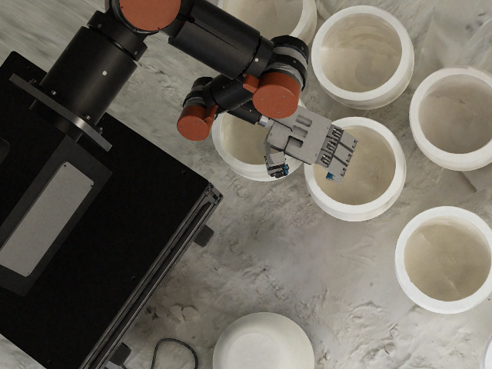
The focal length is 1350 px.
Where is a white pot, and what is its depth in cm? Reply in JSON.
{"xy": [354, 66], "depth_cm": 319.1}
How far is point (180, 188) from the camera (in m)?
2.839
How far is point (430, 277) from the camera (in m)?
3.019
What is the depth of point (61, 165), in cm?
249.2
